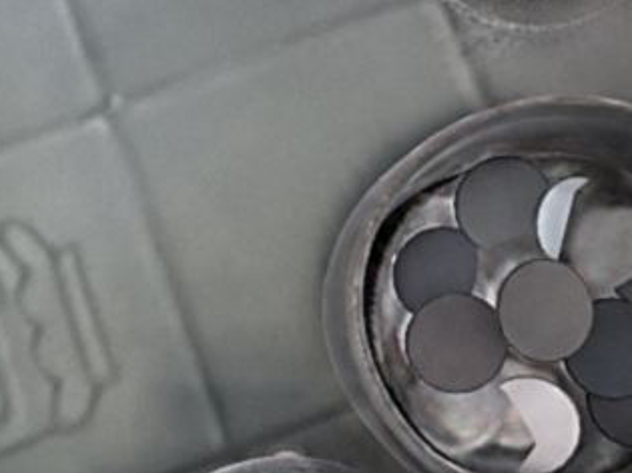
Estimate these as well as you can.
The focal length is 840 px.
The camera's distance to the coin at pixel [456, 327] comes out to twenty centimetres.
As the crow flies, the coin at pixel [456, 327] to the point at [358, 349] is four centimetres.
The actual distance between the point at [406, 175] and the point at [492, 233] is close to four centimetres.
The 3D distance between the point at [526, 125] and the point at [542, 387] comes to six centimetres.
